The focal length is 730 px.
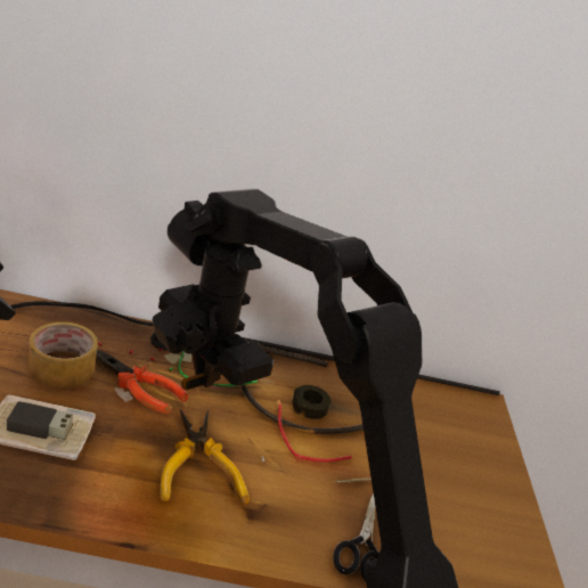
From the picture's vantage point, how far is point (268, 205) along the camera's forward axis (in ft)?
2.70

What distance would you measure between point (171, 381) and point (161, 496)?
0.20 meters

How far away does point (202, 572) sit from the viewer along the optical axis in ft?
2.75

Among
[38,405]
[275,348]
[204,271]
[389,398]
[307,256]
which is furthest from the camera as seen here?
[275,348]

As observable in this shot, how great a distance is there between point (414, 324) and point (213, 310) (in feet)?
0.93

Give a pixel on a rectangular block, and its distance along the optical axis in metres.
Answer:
(14, 411), 0.930 metres

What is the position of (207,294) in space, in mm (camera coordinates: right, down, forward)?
(-105, 1, 885)

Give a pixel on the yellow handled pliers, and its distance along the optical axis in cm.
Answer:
[209,448], 96.3 cm

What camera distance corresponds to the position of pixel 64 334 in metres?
1.08

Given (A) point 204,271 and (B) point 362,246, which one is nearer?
(B) point 362,246

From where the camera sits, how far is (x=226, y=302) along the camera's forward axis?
2.909 ft

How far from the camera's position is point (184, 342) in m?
0.86

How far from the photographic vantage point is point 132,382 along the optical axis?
1.04 metres

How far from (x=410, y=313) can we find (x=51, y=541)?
48.7 cm

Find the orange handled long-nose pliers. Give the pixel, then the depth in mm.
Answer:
(123, 375), 1042 mm

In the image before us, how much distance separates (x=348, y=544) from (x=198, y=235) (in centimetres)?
41.5

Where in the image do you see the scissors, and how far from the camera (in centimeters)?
[372,547], 89.7 centimeters

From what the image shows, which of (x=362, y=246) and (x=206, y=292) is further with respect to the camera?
(x=206, y=292)

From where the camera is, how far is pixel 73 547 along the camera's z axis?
0.83 meters

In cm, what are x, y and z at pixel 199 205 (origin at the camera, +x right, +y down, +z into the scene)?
(-12.0, -11.2, 92.7)

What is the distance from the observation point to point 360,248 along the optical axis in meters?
0.71
